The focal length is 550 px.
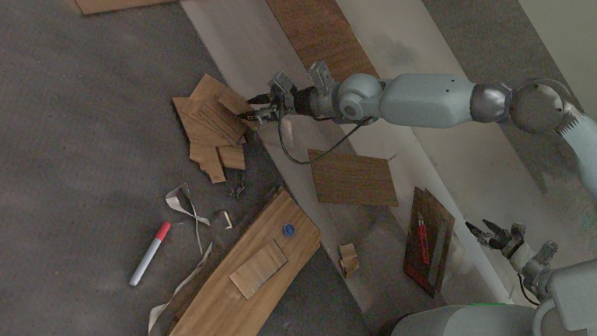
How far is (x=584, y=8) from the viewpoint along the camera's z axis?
4.662 ft

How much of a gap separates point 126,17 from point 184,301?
0.668 metres

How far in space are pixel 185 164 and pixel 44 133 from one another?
29.8cm

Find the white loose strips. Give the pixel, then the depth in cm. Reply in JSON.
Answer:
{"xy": [172, 201], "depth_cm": 114.5}

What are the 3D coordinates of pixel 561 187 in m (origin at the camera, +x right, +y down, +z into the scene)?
(0.774, 0.056, 1.612)

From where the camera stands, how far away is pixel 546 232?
168.7cm

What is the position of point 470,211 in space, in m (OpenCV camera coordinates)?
(0.572, 0.146, 1.823)

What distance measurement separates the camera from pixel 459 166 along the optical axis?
5.874 ft

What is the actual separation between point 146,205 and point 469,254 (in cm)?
111.2

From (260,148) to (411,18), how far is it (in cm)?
70.1

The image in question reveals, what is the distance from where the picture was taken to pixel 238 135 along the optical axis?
132.6cm

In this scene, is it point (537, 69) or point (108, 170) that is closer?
point (108, 170)

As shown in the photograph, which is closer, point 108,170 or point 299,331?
point 108,170

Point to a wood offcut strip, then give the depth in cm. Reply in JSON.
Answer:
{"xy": [259, 271], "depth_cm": 119.5}

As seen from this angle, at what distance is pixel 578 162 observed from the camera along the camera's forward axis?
0.919m

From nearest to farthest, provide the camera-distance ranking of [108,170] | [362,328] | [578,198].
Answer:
[108,170] < [362,328] < [578,198]

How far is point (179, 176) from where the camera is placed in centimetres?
120.5

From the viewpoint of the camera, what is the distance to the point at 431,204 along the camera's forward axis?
1.752 m

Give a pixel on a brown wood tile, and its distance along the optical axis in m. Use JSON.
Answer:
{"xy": [370, 182], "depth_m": 1.605}

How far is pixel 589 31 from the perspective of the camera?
4.698 ft
